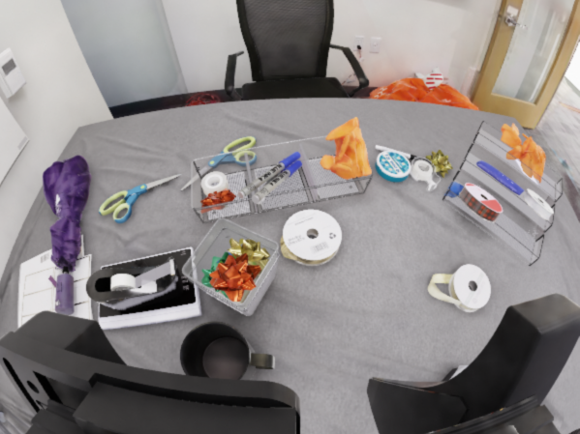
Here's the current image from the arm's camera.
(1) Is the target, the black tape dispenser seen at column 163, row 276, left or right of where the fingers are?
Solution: I'd say left.
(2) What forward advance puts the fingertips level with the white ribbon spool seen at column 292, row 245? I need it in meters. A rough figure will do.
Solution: Close to 0.33 meters.
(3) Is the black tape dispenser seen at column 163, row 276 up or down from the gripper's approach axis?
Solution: Move down.
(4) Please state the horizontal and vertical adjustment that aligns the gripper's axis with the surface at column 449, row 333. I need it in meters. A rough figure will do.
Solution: In the gripper frame, pointing the fingers straight at the surface at column 449, row 333 calls for a shift of 0.26 meters to the right and 0.15 meters down.
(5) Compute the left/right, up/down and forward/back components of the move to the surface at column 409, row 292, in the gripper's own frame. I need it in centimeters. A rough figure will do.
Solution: It's 19 centimeters to the right, 10 centimeters down and 28 centimeters forward.
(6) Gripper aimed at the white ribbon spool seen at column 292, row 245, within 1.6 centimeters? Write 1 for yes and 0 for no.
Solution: 0
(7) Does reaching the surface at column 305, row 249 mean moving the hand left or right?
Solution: Should be right.
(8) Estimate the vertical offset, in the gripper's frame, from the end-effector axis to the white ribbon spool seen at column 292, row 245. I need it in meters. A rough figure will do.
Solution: The gripper should go 0.04 meters down.
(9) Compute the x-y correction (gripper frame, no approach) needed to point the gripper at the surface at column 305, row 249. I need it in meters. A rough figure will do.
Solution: Aligning the claw with the surface at column 305, row 249 in the gripper's frame takes 0.02 meters to the right and 0.04 meters down.
